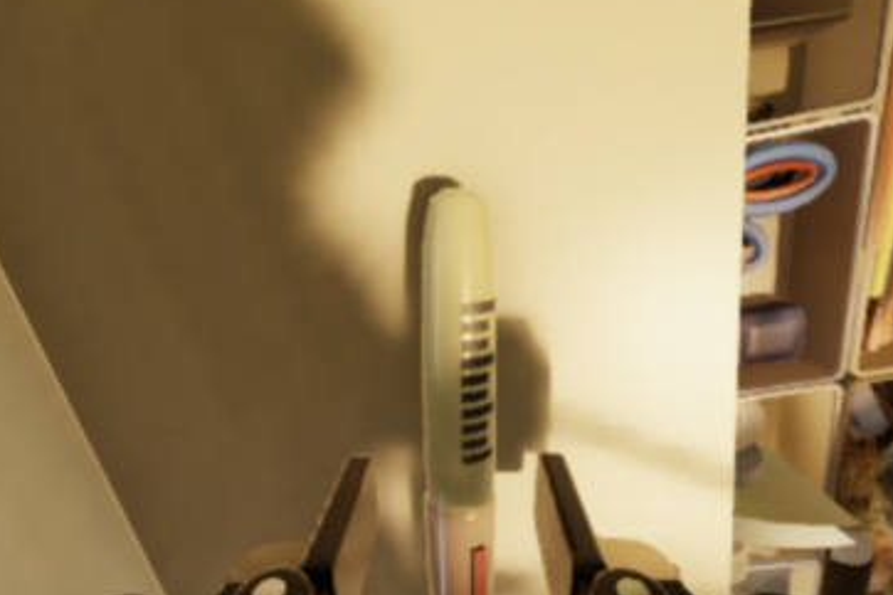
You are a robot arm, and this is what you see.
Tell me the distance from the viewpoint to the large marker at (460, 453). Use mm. about 106 millimeters
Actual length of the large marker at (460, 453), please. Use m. about 0.078 meters
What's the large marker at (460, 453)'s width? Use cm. about 1.7 centimeters
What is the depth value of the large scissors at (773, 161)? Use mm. about 247 millimeters
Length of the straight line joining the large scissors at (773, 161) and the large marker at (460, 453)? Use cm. about 26.7 centimeters
